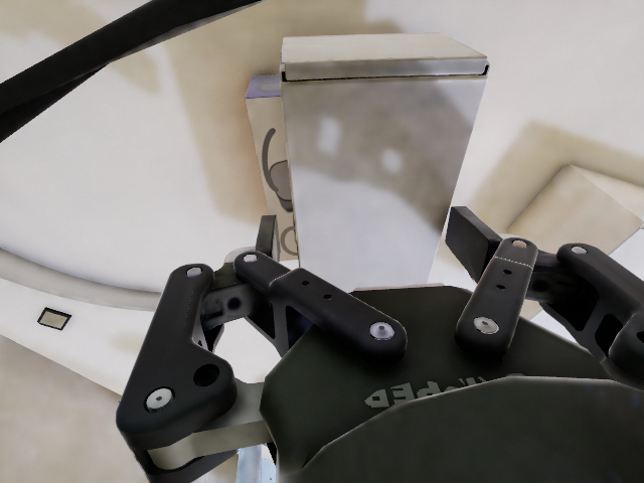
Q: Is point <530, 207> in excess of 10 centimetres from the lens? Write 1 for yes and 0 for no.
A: 1
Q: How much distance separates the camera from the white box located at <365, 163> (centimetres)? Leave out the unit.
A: 13.7
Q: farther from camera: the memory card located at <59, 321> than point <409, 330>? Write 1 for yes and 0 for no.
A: 1
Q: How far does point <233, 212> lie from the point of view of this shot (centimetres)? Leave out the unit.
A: 26.3
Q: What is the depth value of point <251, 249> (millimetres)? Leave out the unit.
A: 130
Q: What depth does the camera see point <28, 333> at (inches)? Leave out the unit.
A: 13.6
